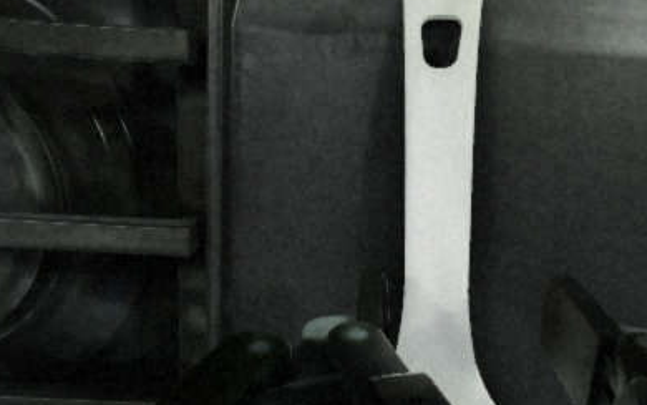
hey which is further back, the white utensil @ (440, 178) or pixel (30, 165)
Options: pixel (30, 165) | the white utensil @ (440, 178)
pixel (30, 165)
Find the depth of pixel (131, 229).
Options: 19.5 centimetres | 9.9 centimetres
19.5 centimetres
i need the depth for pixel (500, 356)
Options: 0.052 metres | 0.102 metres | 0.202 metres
0.202 metres
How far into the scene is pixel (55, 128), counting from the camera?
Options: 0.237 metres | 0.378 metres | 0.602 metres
0.237 metres
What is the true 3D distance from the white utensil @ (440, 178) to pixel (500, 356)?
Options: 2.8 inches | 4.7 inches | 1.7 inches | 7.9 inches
2.8 inches
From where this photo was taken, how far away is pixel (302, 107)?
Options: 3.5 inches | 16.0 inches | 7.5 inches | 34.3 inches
7.5 inches
